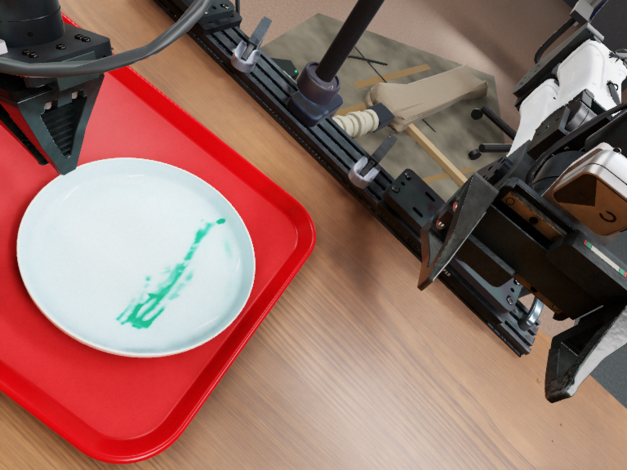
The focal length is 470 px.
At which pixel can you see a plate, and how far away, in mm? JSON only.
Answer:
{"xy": [120, 253], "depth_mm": 392}

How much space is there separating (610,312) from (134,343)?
13.07 inches

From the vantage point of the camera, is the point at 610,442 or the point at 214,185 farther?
the point at 610,442

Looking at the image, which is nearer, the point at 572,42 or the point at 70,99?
the point at 70,99

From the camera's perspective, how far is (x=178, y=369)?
368 millimetres

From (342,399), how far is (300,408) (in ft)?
0.145

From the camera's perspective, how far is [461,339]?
1.753 ft

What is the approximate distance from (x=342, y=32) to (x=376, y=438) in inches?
16.96

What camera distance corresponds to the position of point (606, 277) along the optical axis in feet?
0.980

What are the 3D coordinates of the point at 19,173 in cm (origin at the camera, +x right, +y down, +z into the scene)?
(-24.6, -5.1, 39.4)

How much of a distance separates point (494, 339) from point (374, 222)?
0.650ft

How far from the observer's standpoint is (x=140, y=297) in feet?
1.245

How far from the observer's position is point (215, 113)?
54.6cm

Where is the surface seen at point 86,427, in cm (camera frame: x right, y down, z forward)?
(-15.4, 13.0, 31.9)

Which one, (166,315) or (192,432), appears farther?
(166,315)

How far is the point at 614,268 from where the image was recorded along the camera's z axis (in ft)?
0.993

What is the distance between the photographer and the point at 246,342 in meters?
0.393

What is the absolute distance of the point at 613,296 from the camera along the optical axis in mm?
303
